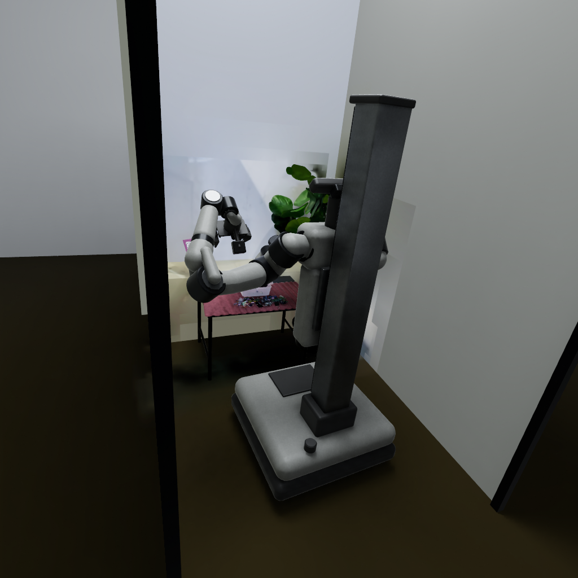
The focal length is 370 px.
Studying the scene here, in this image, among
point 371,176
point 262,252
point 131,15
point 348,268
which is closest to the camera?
point 131,15

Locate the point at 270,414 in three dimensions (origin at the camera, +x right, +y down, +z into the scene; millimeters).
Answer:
(-65, 447, 1319)

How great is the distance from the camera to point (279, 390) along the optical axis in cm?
143.6

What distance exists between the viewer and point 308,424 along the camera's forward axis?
4.194ft

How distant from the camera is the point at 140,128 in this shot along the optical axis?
426 mm

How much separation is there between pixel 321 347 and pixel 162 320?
73.9 centimetres

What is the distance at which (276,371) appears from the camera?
5.035ft

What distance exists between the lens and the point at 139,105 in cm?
41.6

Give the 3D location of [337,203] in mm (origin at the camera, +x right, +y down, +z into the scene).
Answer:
(145, -254, 1098)

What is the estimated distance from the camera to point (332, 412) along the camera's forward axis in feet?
4.058

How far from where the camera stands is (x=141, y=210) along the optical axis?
1.520ft

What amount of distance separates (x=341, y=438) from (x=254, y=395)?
1.164 feet

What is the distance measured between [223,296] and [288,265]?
726 millimetres

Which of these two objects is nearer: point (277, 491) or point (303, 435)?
point (277, 491)

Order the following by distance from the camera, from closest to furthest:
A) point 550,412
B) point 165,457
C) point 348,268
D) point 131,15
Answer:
point 131,15
point 165,457
point 348,268
point 550,412

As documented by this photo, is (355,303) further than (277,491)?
No

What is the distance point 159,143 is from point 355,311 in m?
0.779

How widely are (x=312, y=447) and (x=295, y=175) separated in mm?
1361

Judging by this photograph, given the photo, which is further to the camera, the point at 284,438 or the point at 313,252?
the point at 284,438

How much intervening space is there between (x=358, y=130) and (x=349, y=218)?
22.0 cm

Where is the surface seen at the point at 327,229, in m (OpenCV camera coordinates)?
(0.117, -0.181, 1.123)

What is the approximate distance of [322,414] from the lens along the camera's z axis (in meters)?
1.225

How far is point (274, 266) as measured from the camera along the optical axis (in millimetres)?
1123
